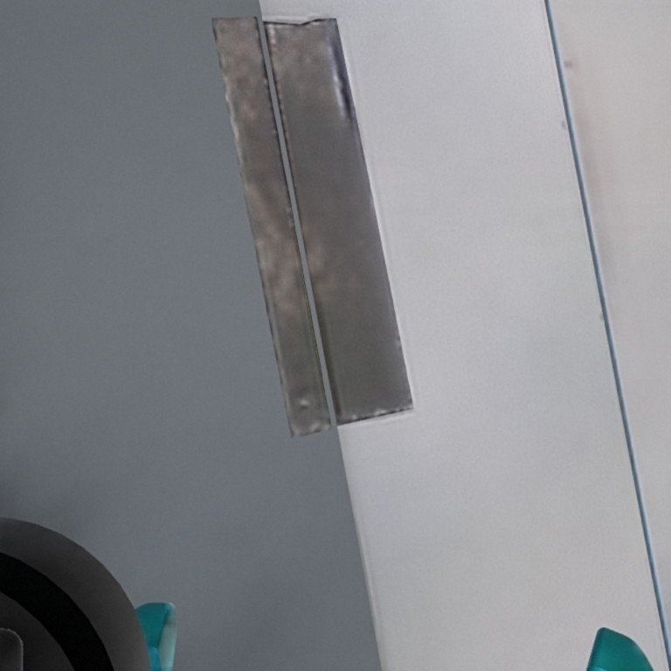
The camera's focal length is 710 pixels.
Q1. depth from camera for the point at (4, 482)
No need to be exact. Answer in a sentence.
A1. Seen from the camera, the point at (4, 482) lies at a depth of 8 inches.

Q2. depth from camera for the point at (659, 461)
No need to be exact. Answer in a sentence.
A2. Seen from the camera, the point at (659, 461) lies at a depth of 12 inches.

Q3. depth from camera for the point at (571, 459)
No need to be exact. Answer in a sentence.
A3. Seen from the camera, the point at (571, 459) lies at a depth of 12 inches.

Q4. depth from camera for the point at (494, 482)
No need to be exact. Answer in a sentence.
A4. Seen from the camera, the point at (494, 482) lies at a depth of 11 inches.

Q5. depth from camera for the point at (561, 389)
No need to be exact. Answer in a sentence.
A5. Seen from the camera, the point at (561, 389) lies at a depth of 12 inches.

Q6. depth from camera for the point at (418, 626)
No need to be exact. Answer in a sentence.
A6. Seen from the camera, the point at (418, 626) lies at a depth of 10 inches.

